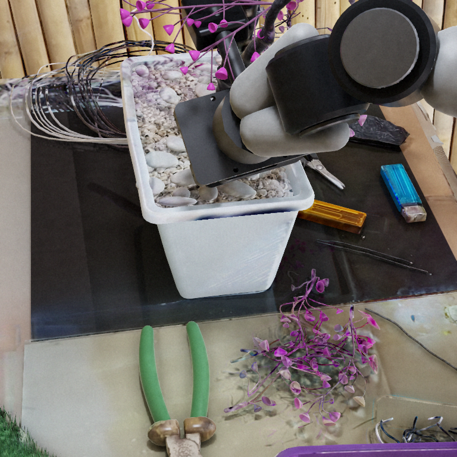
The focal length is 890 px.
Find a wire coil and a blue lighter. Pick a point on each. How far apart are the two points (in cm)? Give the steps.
Wire coil: at (117, 139), depth ≈ 100.4 cm
Blue lighter: at (409, 198), depth ≈ 92.8 cm
Difference across the image ≈ 31.9 cm
Depth difference = 100.4 - 92.8 = 7.6 cm
Distance = √(difference across the image² + depth difference²) = √(31.9² + 7.6²) = 32.8 cm
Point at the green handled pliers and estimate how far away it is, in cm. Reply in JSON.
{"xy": [200, 426], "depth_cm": 70.9}
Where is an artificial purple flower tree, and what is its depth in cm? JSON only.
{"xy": [263, 42], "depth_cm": 70.0}
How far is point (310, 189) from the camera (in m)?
0.759
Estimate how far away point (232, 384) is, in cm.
76.6
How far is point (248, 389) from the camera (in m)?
0.740
